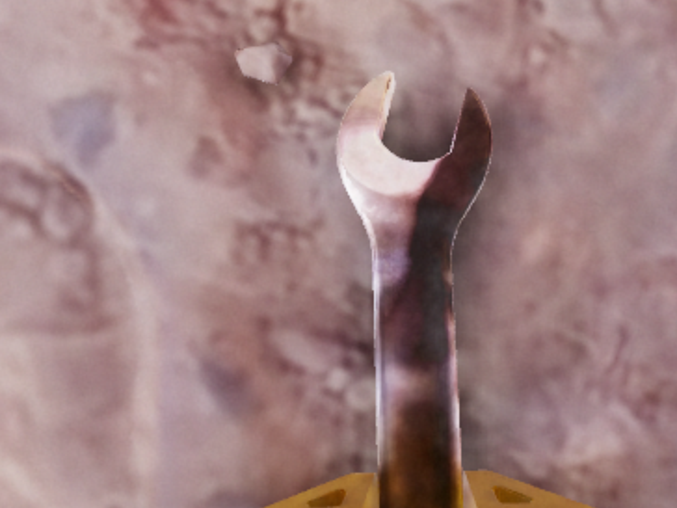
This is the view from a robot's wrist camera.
Relative to the camera, the open-end wrench near (400, 203) sits at a depth of 0.089 meters.
Relative to the camera, the point at (542, 133) sits at a depth of 0.097 meters.
Relative to the camera, the point at (359, 369) sits at a depth of 0.105 meters.
Relative to the camera, the point at (583, 350) sits at a depth of 0.093 meters.
Relative to the camera, the point at (199, 408) sits at a depth of 0.104 meters.
Relative to the camera, the point at (456, 77) sits at a depth of 0.103 meters.
As the crow flies, the open-end wrench near (400, 203) to the point at (359, 369) is 0.039 meters.
The point at (343, 456) appears at a camera distance of 0.106 meters.
